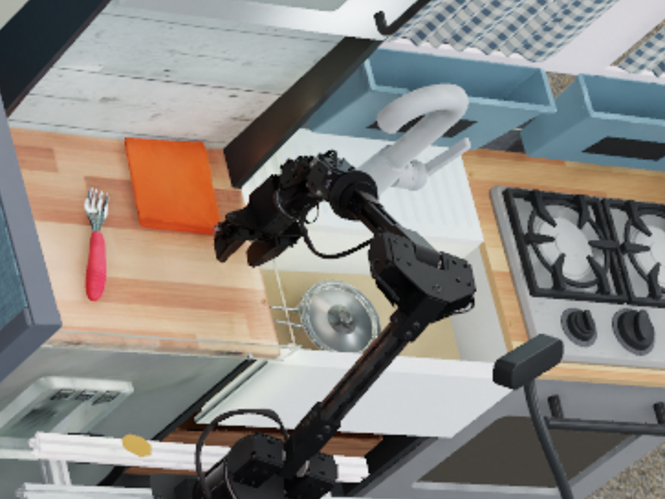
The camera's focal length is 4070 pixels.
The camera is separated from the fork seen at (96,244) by 4.14m.
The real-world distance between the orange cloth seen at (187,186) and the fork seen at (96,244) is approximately 0.16m.
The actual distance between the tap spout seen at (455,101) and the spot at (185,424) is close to 0.57m.
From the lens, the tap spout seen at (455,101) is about 4.24m away.
